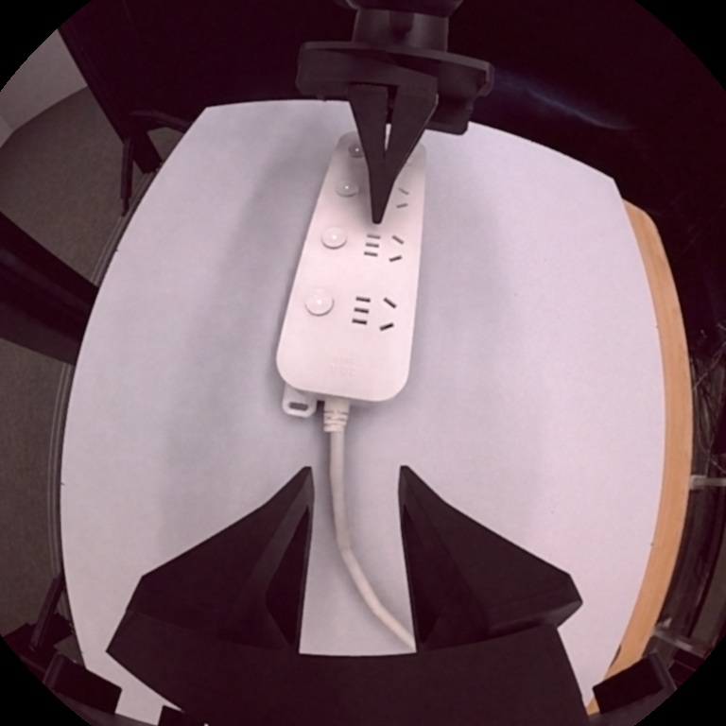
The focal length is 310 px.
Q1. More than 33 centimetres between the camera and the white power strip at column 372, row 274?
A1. no

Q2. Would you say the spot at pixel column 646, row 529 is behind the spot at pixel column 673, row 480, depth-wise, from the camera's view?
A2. no

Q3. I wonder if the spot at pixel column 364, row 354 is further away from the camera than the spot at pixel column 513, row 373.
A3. no

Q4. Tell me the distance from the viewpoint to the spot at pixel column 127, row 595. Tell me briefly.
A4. Somewhere near 13.7 centimetres.

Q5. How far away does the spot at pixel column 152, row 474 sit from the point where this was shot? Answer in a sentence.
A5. I'd estimate 16.3 centimetres.

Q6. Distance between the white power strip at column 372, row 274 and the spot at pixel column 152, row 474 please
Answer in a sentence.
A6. I get 18.7 centimetres.

